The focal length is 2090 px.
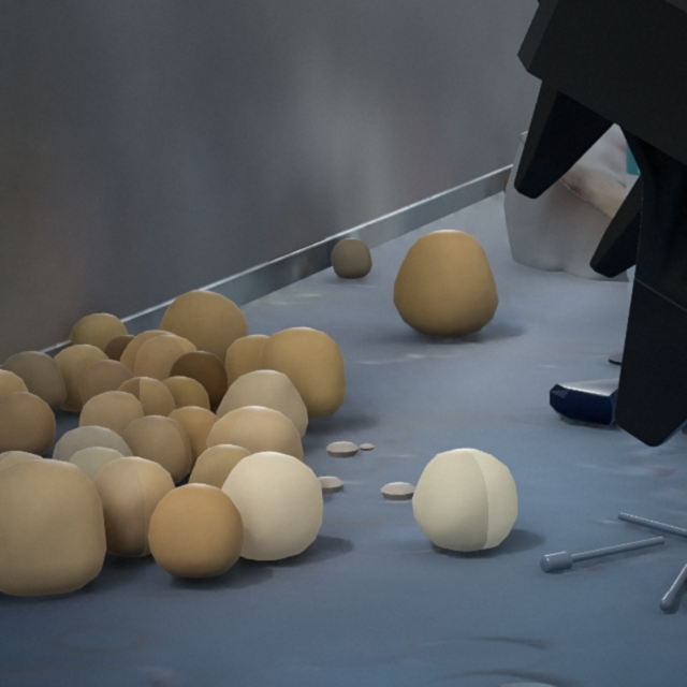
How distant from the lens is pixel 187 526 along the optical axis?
0.592 m

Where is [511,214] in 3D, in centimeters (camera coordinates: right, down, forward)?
(10.0, -7.7, 124.4)

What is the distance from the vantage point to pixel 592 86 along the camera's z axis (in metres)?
0.346

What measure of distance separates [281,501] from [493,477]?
63mm

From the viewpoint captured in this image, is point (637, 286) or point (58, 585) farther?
point (58, 585)

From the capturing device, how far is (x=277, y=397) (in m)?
0.753

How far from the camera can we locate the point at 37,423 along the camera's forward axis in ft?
2.484

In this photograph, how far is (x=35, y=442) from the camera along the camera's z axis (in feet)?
2.485

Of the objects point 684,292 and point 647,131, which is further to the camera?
point 684,292

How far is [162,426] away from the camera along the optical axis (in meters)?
0.713

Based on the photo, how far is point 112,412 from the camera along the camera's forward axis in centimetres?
74.0

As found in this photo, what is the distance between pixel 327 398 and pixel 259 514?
0.180 m

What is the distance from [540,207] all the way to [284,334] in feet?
1.439

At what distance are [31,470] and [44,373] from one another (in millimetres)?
232

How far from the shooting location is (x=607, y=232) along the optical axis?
2.483ft

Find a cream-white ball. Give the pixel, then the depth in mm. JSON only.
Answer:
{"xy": [470, 498], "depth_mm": 616}

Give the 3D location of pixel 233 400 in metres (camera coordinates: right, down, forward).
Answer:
(-0.040, 0.021, 0.756)

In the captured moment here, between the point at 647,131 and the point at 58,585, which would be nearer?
the point at 647,131
